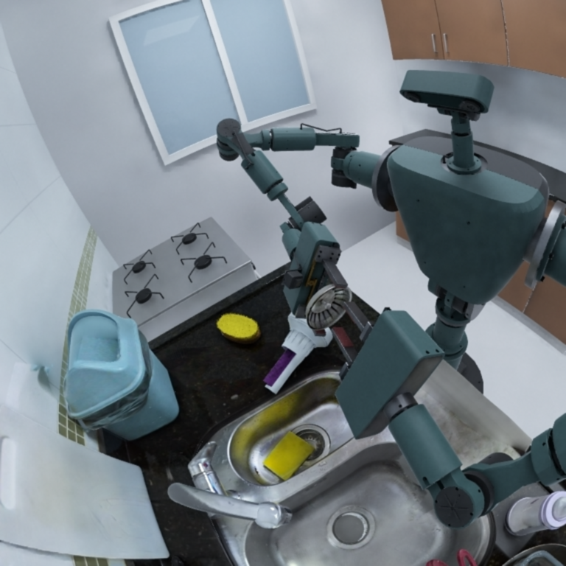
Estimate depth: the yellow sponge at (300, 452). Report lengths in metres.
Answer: 0.625m.
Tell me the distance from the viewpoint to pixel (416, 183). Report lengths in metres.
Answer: 0.466m.
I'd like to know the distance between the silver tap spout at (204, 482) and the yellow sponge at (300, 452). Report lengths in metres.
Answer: 0.279m.
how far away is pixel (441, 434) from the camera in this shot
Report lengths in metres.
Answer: 0.228m.
